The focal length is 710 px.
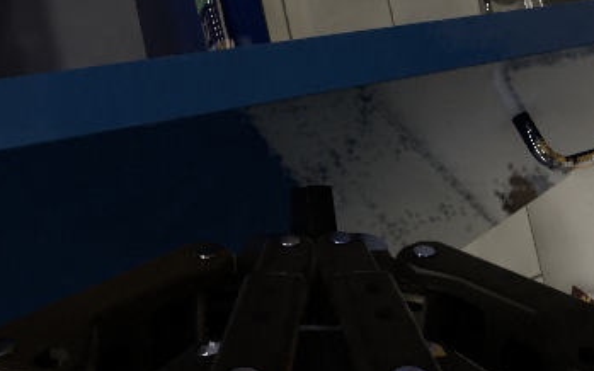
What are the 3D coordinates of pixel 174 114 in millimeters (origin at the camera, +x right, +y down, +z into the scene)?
(-31, -18, 178)

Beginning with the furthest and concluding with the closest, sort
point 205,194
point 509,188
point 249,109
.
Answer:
point 509,188
point 205,194
point 249,109

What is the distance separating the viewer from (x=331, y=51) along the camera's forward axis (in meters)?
0.20

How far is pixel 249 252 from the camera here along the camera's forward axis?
0.554 feet

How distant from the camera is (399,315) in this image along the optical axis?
0.12 metres

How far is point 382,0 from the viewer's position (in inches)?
46.12

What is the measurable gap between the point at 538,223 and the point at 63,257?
1.16m

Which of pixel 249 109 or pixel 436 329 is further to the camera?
pixel 249 109

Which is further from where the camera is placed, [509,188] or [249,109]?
[509,188]

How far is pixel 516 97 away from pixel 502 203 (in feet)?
0.68

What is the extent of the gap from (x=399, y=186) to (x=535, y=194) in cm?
20.0

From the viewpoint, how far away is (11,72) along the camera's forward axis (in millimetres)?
881

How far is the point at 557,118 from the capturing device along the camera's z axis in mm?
324

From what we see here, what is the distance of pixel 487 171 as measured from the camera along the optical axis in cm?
36.5

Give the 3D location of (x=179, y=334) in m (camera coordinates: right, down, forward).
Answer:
(-0.027, 0.034, 0.165)

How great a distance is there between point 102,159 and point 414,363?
104 millimetres

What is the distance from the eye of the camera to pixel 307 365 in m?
0.12

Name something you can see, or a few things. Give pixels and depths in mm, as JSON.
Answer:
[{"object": "granola bar", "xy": [222, 33], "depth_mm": 699}]
